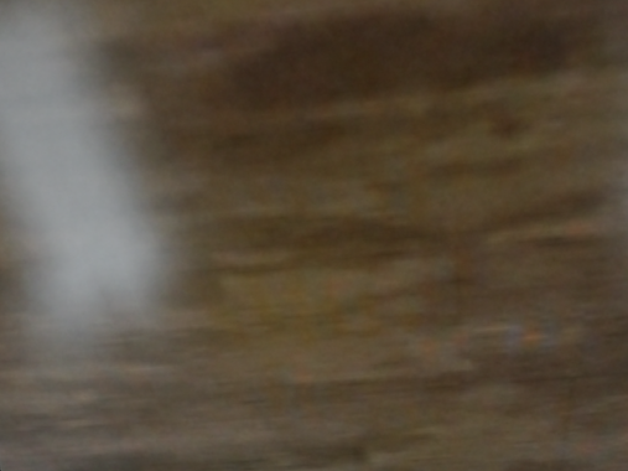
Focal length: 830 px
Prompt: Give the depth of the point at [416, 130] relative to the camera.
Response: 23 in

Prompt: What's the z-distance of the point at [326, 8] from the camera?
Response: 20 in

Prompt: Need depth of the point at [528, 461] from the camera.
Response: 37 in

